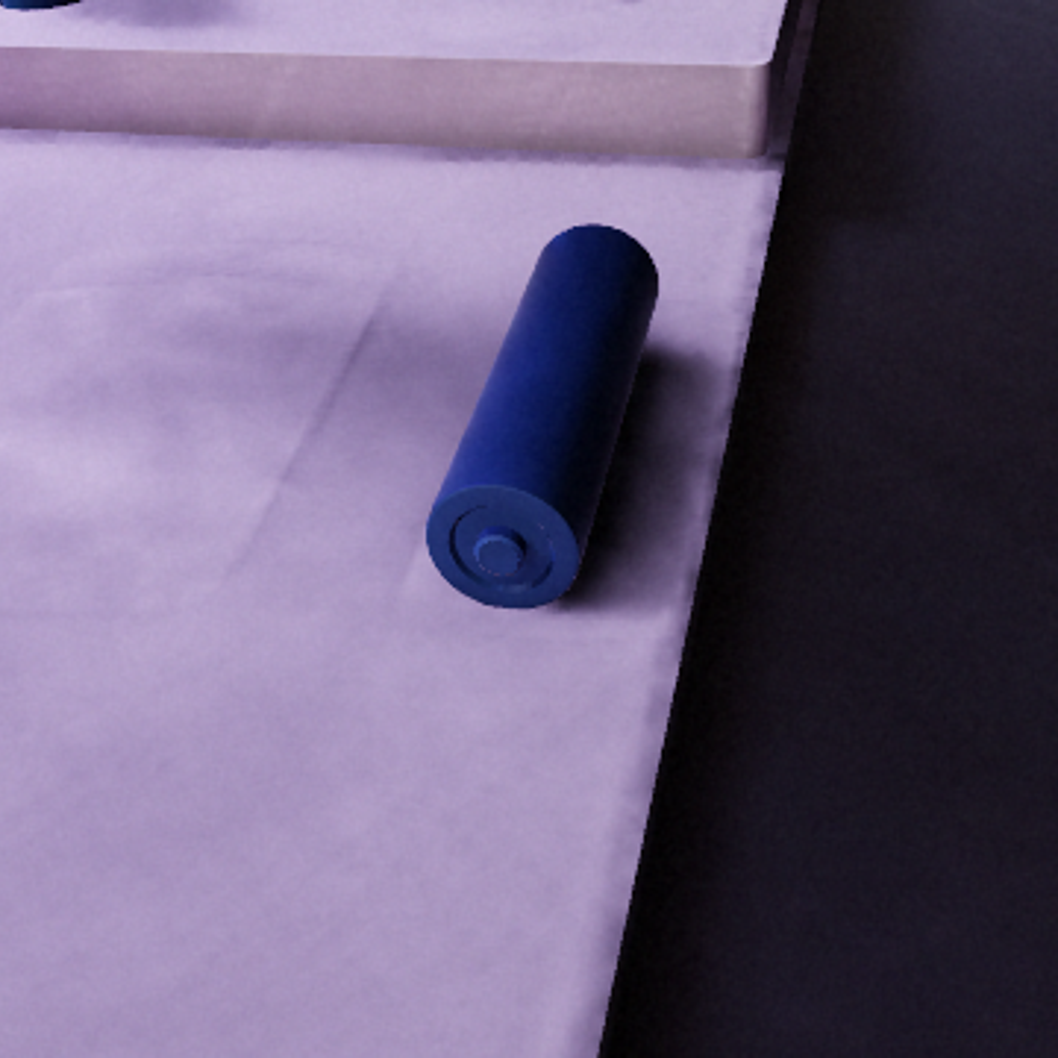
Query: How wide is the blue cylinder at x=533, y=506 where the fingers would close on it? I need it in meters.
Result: 0.014 m
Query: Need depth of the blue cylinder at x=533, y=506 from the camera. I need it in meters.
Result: 0.131 m
